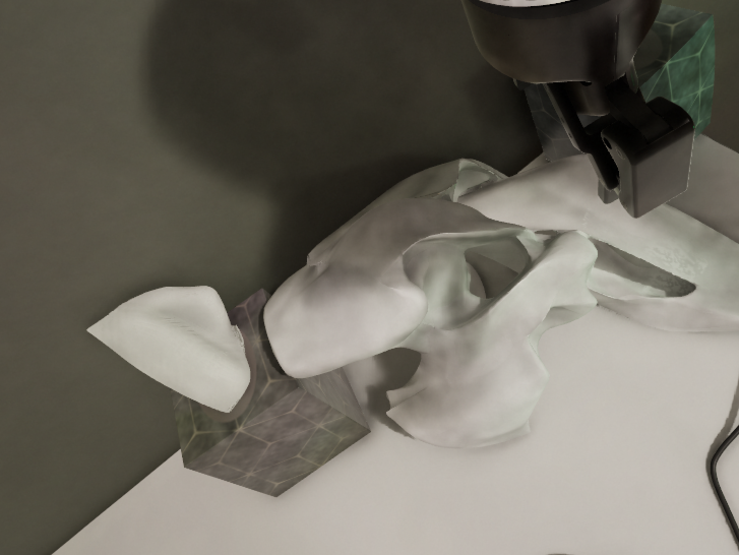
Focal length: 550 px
Query: Is the paper tissue located at (186,325) or the white crumpled cloth located at (376,287) the nearer one? Tell me briefly.
Result: Looks like the white crumpled cloth.
Query: Is the point at (478,245) or the point at (569,58) the nearer one? Tell me briefly.
Result: Looks like the point at (569,58).
Query: depth from camera for the point at (98,342)
Tell me briefly.
Result: Looks like 47.9 centimetres.
Query: For this image, determine the depth of the point at (449,117). Tell me briefly.
Result: Estimated at 50.6 centimetres.
Query: If I drew a straight line from the paper tissue located at (186,325) to the white crumpled cloth located at (376,287), how long would it be? Tell me briefly.
Result: About 20.7 centimetres apart.
Query: Tell me the distance between the camera and the point at (362,527). Answer in a sentence.
Result: It's about 48.7 centimetres away.
Query: What distance is the point at (166,234) from the camera at? Answer in a sentence.
Result: The camera is 44.2 centimetres from the point at (166,234).
Query: Compute the depth of the point at (311,434) in camera coordinates. Answer in a sentence.
Result: Its depth is about 48.2 centimetres.
